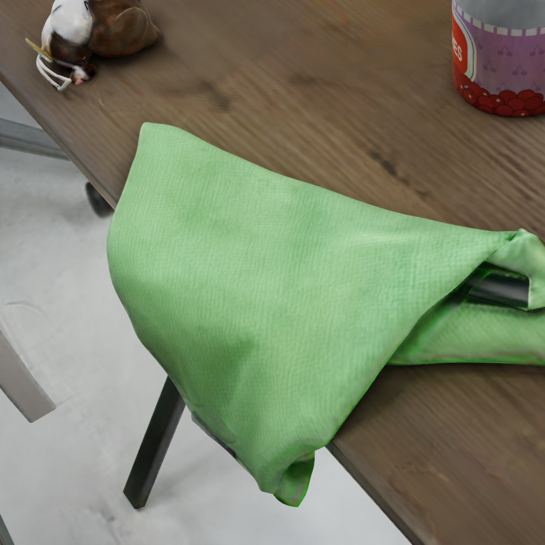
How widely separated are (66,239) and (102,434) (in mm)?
340

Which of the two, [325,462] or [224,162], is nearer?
[224,162]

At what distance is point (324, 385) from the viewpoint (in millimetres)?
363

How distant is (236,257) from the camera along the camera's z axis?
407 mm

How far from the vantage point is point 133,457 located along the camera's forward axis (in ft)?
3.861

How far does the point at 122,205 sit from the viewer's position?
44.3 centimetres

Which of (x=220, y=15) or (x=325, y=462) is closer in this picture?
(x=220, y=15)

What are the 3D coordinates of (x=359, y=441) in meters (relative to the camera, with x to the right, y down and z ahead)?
(0.033, 0.065, 0.366)

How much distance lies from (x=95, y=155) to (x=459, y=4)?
19.6cm

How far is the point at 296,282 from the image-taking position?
0.388 m

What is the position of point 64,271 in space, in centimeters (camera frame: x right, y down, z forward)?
(-30.1, -0.2, 137.4)

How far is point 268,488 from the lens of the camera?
393 millimetres

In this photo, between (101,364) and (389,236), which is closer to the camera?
(389,236)

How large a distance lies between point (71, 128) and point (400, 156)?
174mm

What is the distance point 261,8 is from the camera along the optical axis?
538 millimetres

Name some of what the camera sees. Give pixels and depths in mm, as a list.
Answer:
- green cloth [203, 236]: 417 mm

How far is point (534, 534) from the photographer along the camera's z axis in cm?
33.4

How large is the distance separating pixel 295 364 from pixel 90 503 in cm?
84.5
